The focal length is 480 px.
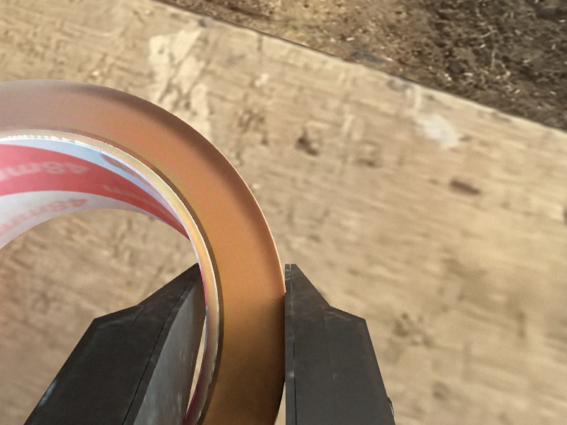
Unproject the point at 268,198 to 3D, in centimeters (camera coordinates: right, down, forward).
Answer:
(-0.7, -0.6, 20.9)

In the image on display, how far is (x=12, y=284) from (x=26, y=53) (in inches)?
4.49

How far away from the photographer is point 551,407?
0.18 m

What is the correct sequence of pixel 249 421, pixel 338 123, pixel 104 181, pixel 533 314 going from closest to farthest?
1. pixel 249 421
2. pixel 104 181
3. pixel 533 314
4. pixel 338 123

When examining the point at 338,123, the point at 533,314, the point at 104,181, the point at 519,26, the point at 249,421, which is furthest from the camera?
the point at 519,26

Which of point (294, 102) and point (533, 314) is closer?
point (533, 314)

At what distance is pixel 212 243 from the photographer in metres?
0.09

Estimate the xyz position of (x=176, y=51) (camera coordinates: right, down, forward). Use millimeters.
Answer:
(-52, -79, 234)

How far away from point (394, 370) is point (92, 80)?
18.8 centimetres

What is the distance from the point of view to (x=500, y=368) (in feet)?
0.61

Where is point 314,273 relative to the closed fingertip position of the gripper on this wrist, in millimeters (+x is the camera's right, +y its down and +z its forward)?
(21, 11, 89)

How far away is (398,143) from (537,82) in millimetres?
420

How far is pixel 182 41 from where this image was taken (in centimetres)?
23.6

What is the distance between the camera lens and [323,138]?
8.63 inches

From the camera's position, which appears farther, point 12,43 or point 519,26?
point 519,26

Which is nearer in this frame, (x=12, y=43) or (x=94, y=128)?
(x=94, y=128)

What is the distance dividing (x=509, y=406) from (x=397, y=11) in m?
0.50

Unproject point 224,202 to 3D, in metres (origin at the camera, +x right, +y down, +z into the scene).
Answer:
(-0.011, -0.002, 0.092)

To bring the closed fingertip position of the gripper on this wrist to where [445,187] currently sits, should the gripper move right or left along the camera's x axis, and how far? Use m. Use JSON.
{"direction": "right", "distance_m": 0.080}

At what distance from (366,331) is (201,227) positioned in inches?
1.46

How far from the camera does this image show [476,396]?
0.18 m

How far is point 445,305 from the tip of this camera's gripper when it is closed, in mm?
115

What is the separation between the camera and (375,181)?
212 mm

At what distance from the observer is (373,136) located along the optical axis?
22.0cm

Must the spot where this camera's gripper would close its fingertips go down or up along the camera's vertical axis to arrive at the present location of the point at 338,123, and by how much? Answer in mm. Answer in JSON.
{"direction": "up", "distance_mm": 55}

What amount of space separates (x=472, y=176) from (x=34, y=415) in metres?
0.20

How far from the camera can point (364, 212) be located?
0.21 meters
